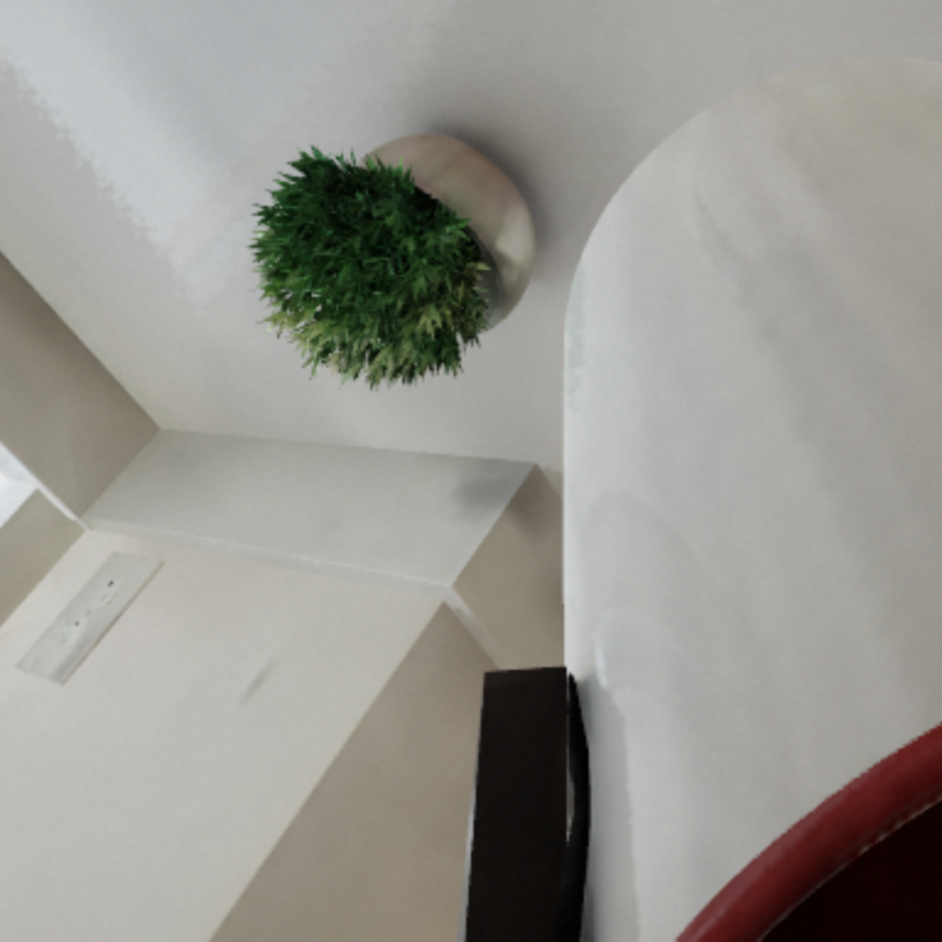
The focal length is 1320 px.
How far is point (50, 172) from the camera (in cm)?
89.0
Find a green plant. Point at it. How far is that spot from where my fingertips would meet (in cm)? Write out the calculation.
Where the fingertips would meet: at (598, 758), depth ≈ 10.6 cm
Green plant: at (401, 214), depth ≈ 57.7 cm
Ahead = object depth - fingertip depth = 57.7 - 10.6 = 47.1 cm
Right of the fingertips ≈ -7.3 cm
Down from the fingertips ≈ -13.5 cm
Straight-line distance = √(ahead² + right² + down²) = √(47.1² + (-7.3)² + (-13.5)²) = 49.5 cm
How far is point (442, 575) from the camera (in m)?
0.812
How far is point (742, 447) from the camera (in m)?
0.092
